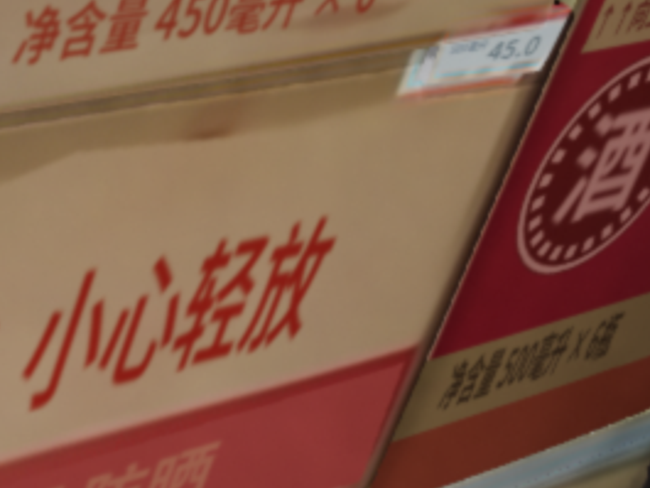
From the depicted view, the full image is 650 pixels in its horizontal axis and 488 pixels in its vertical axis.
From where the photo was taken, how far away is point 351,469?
132.2 centimetres

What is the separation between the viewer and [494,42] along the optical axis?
1158mm

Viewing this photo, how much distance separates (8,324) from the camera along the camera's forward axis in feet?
3.470

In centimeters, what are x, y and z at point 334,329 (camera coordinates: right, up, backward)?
(0.5, -4.0, -122.7)

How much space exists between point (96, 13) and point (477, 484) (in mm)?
551

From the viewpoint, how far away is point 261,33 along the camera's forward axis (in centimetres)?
104.2

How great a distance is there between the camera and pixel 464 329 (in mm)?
1329

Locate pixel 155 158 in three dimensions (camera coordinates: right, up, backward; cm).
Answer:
(-6.7, 3.4, -105.5)

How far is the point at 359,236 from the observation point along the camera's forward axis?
119.2 centimetres

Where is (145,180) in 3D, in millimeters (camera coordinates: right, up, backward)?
(-71, 25, -1060)

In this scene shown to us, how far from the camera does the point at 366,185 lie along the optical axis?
3.838 ft

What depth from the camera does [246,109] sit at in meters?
1.075

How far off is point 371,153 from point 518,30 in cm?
8.5

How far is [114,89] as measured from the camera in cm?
100.3
